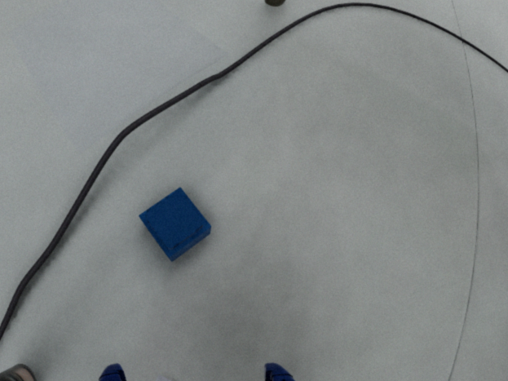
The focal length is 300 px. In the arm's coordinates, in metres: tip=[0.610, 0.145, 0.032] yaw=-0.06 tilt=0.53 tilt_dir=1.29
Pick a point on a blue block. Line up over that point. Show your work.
Blue block: pixel (165, 218)
Going straight down, the gripper lands at: (223, 348)
Offset right in the image ~ -0.036 m
Offset up in the image ~ 0.078 m
Image right, in the arm's axes = (cos(yaw), sin(yaw)) = (cos(-0.06), sin(-0.06)) = (0.998, -0.060)
Image up, in the arm's axes = (-sin(yaw), cos(yaw)) = (0.060, 0.998)
Move = offset right * image right + offset up * image up = -0.036 * (0.998, -0.060) + 0.078 * (0.060, 0.998) = (-0.031, 0.080) m
Target = tip + move = (0.610, 0.145) + (-0.031, 0.080) = (0.579, 0.225) m
Distance to move = sqrt((-0.031)**2 + 0.080**2) = 0.086 m
Lined up already (within 0.02 m)? 0.086 >= 0.02, so no
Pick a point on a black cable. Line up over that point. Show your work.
Black cable: pixel (86, 189)
Going straight down, the gripper lands at: (223, 348)
Offset right in the image ~ -0.091 m
Offset up in the image ~ 0.093 m
Image right, in the arm's axes = (cos(yaw), sin(yaw)) = (cos(-0.06), sin(-0.06)) = (0.998, -0.060)
Image up, in the arm's axes = (-sin(yaw), cos(yaw)) = (0.060, 0.998)
Move = offset right * image right + offset up * image up = -0.091 * (0.998, -0.060) + 0.093 * (0.060, 0.998) = (-0.085, 0.098) m
Target = tip + move = (0.610, 0.145) + (-0.085, 0.098) = (0.525, 0.243) m
Distance to move = sqrt((-0.085)**2 + 0.098**2) = 0.130 m
Lined up already (within 0.02 m)? 0.130 >= 0.02, so no
